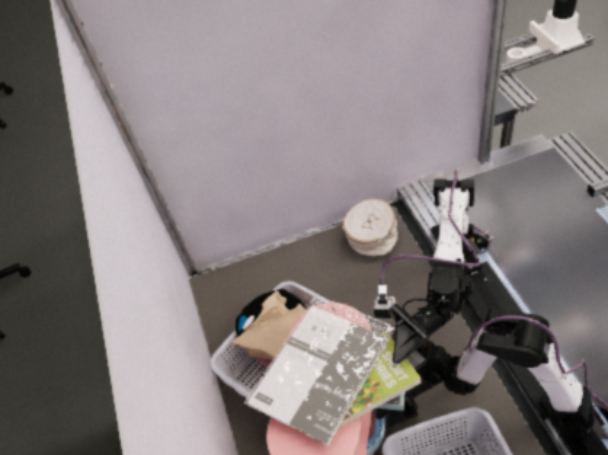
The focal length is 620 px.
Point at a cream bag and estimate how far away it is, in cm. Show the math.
Position in the image: (376, 234)
Edge pixels: (369, 199), (369, 255)
Size in pixels = 255 − 199 = 56 px
Actual size ≈ 17.2 cm
Depth = focal length × actual size ÷ size in pixels = 620 × 17.2 ÷ 56 = 190.4 cm
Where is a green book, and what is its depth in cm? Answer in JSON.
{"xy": [397, 377], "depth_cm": 124.2}
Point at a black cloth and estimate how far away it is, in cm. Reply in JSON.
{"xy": [253, 311], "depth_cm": 172.2}
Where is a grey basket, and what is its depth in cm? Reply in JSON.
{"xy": [393, 452], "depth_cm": 147.5}
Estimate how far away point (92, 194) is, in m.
0.96
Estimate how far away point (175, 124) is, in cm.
163.0
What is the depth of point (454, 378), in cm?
145.4
